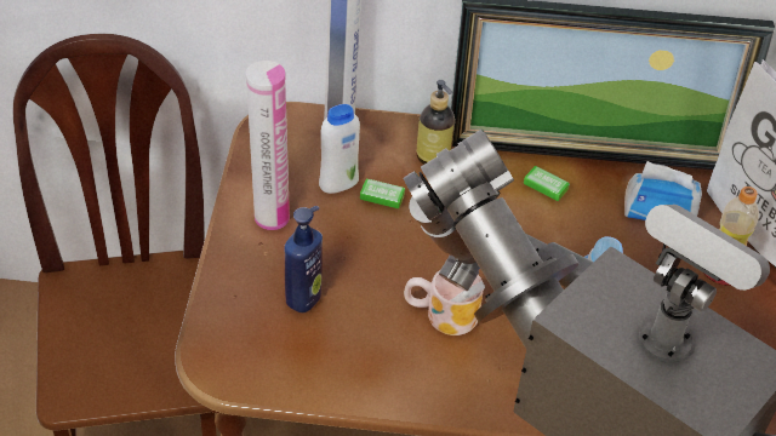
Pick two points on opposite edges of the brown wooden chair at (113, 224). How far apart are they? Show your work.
Real span ~ 80.7 cm
Edges: (98, 34), (129, 421)
Apparent span = sqrt((129 - 98)**2 + (421 - 34)**2) = 388 px
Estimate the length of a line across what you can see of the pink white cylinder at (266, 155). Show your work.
Real span ~ 6.9 cm
Edges: (250, 156), (287, 155)
Apparent span = sqrt((287 - 250)**2 + (156 - 155)**2) = 37 px
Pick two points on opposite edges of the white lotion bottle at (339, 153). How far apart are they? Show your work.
Real span ~ 7.5 cm
Edges: (321, 153), (357, 154)
Apparent span = sqrt((357 - 321)**2 + (154 - 153)**2) = 36 px
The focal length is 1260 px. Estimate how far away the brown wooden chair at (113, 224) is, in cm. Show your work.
Depth = focal length * real span / apparent span = 1260 * 80.7 / 388 = 262.1 cm
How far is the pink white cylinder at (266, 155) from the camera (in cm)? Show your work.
Depth = focal length * real span / apparent span = 1260 * 6.9 / 37 = 235.0 cm
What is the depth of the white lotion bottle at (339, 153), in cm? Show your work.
Depth = focal length * real span / apparent span = 1260 * 7.5 / 36 = 262.5 cm
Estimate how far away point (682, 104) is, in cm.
265.2
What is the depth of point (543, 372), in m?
1.694
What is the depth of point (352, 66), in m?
2.582
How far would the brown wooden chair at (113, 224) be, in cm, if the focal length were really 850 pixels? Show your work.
Depth = focal length * real span / apparent span = 850 * 80.7 / 388 = 176.8 cm
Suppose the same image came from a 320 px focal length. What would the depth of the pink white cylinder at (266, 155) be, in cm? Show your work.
Depth = focal length * real span / apparent span = 320 * 6.9 / 37 = 59.7 cm
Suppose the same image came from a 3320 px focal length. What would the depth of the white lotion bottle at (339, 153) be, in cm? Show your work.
Depth = focal length * real span / apparent span = 3320 * 7.5 / 36 = 691.7 cm
